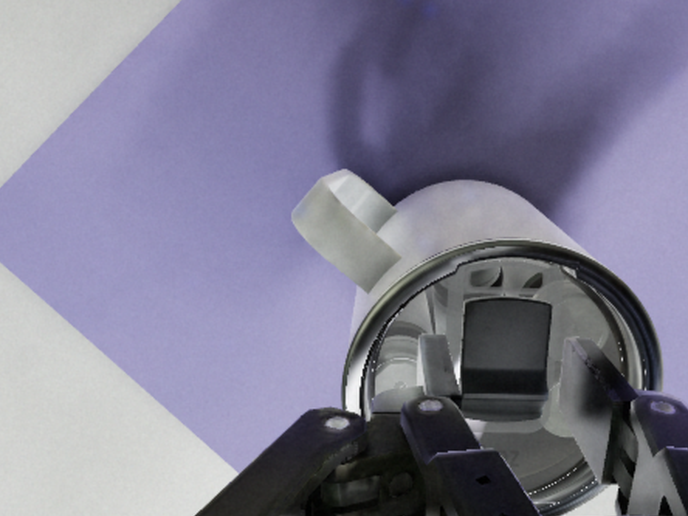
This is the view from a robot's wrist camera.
How far ahead, along the approach direction, is the white mug located at (338, 217) from the gripper fingers?
[A] 5 centimeters [B] 2 centimeters [C] 10 centimeters [D] 1 centimeter

D

How far would my fingertips travel in a straight line to get to the spot at (169, 230)?
[A] 15 centimeters [B] 7 centimeters [C] 31 centimeters

A

Operator question: is the white mug located at (338, 217) on the right of the gripper?
[A] No [B] Yes

A

Teleop check: in the wrist view, should I jog up or down to line up with the white mug located at (338, 217), and how far?
[A] 4 centimeters up [B] 4 centimeters down

A

